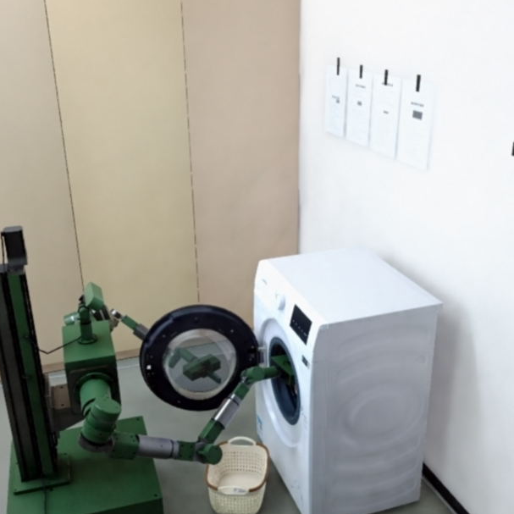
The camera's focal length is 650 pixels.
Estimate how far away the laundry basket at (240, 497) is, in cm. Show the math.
Actual span: about 24.0 cm
Edge pixels: (205, 470), (265, 482)
Span in the image = sqrt((265 - 205)^2 + (482 - 470)^2) = 61 px
Distance from the camera = focal length * actual span / span in the image = 650 * 24.0 / 61 = 255.7 cm
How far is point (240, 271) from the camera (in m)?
3.605
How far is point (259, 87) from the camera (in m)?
3.260
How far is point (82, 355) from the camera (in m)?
2.114
